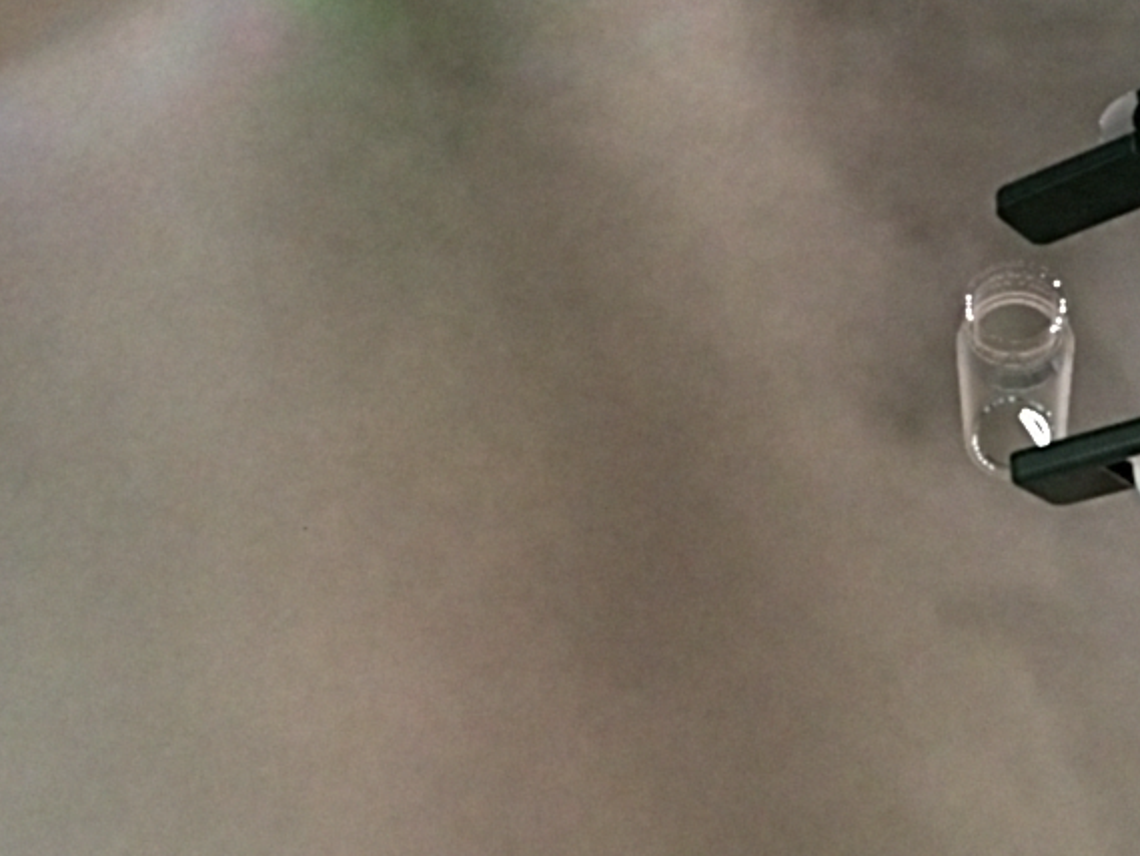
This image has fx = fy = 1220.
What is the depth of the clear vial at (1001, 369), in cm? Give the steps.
True size ~ 2.6 cm
Edge pixels: (959, 369), (1071, 369)
Size in pixels = 1071 - 959 = 112 px
Distance from the camera = focal length * true size / size in pixels = 1220 * 2.6 / 112 = 28.3 cm
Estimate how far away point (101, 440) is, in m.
0.41
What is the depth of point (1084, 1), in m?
0.40
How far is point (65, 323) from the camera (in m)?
0.44
